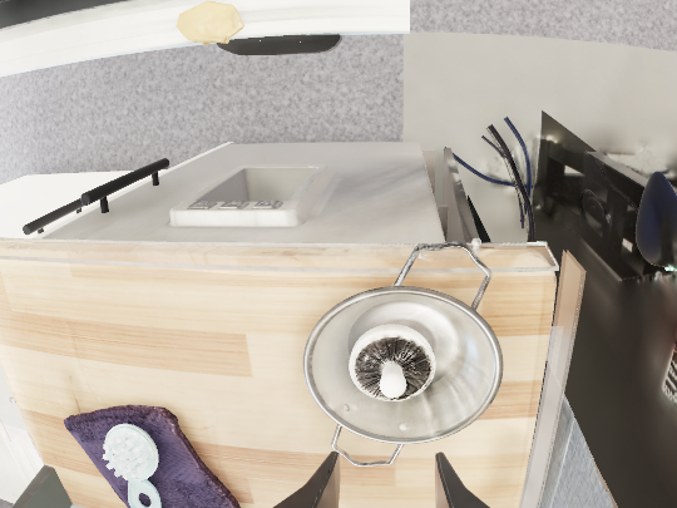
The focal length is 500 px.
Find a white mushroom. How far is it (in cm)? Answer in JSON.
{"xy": [381, 359], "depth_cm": 24.7}
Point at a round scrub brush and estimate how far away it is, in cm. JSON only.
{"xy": [129, 454], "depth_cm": 27.4}
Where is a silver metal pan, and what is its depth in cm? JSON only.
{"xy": [329, 370], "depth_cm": 26.3}
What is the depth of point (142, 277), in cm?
26.3
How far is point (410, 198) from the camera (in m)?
0.458
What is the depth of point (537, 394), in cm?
28.5
